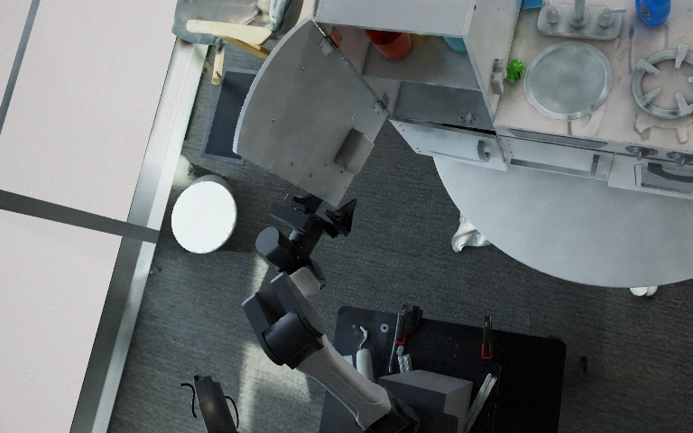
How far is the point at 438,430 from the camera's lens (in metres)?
1.199

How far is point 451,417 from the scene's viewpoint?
1.195 meters

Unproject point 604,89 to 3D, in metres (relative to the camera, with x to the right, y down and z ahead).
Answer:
(0.502, -0.247, 1.216)

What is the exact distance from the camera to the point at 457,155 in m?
1.615

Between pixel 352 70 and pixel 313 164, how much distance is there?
200 mm

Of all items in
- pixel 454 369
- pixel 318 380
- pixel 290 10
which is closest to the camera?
pixel 318 380

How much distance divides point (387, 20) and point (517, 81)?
1.362ft

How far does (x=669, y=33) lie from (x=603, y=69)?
132 mm

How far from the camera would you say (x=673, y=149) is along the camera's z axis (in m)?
1.158

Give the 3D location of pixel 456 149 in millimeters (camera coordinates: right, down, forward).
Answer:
(273, -167, 1554)

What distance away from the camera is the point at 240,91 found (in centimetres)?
288.9

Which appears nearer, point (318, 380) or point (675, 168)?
point (318, 380)

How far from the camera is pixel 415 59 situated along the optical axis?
119.2 cm

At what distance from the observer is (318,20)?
101.9 cm

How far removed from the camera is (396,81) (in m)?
1.427

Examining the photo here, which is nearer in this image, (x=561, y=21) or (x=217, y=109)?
(x=561, y=21)

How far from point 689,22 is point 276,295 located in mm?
931
